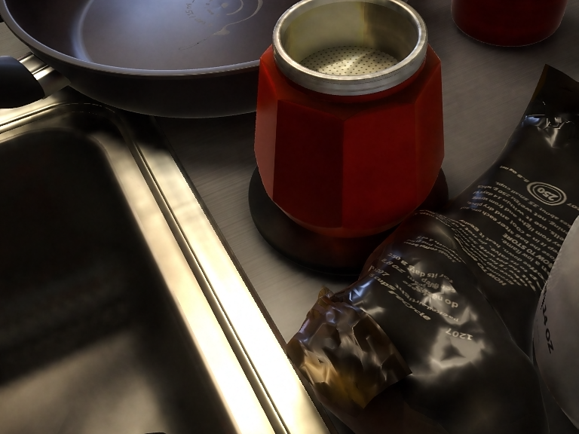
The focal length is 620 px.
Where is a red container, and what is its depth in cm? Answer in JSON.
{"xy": [340, 144], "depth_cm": 27.8}
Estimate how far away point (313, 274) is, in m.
0.34
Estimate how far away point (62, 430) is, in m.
0.48
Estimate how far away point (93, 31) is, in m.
0.49
